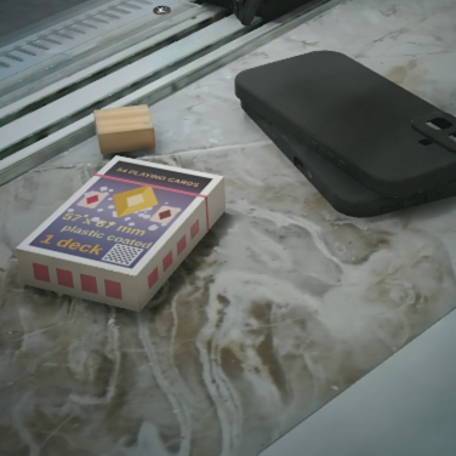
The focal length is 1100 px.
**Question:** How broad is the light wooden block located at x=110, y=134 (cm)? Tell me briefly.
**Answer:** The light wooden block located at x=110, y=134 is roughly 3.1 centimetres across.

